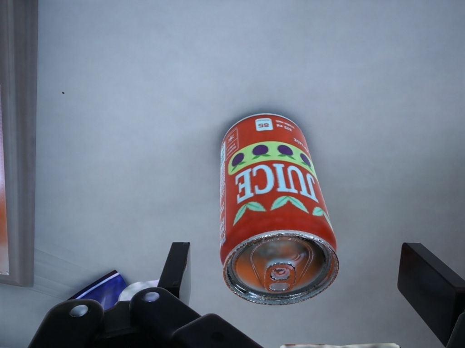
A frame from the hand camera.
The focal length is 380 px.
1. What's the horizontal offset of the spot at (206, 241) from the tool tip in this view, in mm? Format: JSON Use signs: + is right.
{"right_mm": -43}
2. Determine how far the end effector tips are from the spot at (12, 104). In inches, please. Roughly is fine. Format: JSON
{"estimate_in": 7}
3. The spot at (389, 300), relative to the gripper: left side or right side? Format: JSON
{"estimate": "right"}
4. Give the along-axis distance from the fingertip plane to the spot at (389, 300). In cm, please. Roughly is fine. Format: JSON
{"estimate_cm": 17}
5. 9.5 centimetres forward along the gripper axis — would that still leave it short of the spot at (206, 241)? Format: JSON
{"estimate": true}
